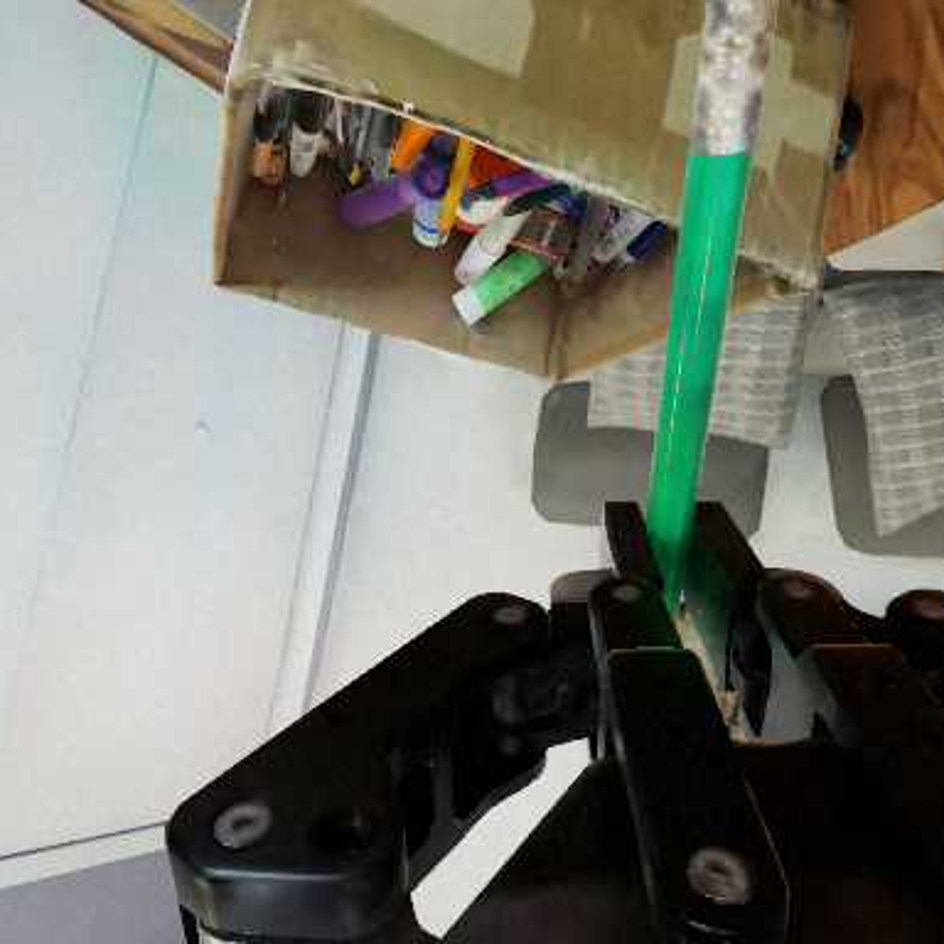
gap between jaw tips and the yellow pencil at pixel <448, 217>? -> 26.5 cm
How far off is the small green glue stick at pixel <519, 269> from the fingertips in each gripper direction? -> 2.6 cm to the left / 2.3 cm up / 32.3 cm forward
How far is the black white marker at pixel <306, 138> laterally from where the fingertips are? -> 12.2 cm to the left
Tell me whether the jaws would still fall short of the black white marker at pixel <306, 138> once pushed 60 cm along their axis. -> no
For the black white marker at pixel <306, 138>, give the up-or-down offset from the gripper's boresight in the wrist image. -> 8.9 cm up
